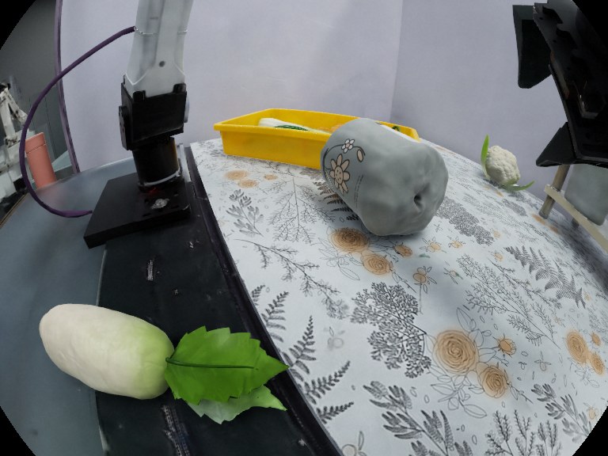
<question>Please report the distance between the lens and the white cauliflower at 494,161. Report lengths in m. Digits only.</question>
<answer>0.407</answer>
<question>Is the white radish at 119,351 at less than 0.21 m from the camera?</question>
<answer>yes</answer>
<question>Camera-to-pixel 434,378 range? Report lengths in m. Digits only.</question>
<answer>0.123</answer>
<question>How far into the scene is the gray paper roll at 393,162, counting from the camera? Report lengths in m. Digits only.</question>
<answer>0.191</answer>
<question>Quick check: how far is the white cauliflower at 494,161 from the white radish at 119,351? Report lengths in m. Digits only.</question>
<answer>0.641</answer>
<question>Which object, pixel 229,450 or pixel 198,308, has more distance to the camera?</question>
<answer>pixel 198,308</answer>
